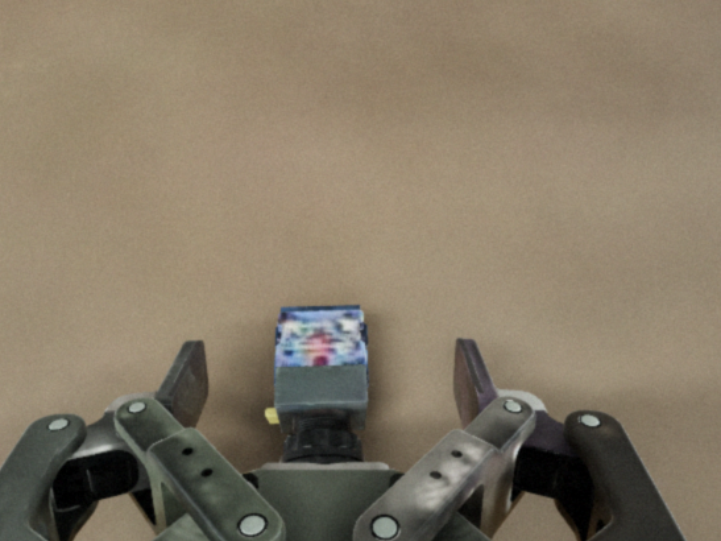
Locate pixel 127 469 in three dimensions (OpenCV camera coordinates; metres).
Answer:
(-0.060, 0.051, 0.148)

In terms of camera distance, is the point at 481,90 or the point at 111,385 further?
the point at 481,90

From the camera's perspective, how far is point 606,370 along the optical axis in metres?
0.240

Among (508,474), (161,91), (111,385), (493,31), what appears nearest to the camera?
(508,474)

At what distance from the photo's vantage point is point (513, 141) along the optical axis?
0.299 metres

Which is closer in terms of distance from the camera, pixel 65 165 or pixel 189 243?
pixel 189 243

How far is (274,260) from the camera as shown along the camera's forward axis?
261 millimetres

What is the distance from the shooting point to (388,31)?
34.0cm

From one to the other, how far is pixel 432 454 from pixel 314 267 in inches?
5.56

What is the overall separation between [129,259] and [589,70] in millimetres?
266

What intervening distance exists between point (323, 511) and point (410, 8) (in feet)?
1.025

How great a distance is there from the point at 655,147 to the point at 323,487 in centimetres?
25.8

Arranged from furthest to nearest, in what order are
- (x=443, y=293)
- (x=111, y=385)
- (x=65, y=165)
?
(x=65, y=165), (x=443, y=293), (x=111, y=385)

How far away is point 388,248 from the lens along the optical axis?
0.871ft

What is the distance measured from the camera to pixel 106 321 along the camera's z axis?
0.801 feet

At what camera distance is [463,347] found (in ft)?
0.616

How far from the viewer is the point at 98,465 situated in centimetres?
14.6

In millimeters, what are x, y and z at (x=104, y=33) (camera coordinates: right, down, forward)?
(-150, -139, 335)

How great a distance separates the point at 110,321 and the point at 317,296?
0.289 feet

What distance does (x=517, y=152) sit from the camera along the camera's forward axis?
296mm

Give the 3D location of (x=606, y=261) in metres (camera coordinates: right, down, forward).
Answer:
(0.112, -0.004, 0.265)

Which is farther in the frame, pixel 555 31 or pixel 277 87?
pixel 555 31

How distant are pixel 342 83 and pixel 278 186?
78mm
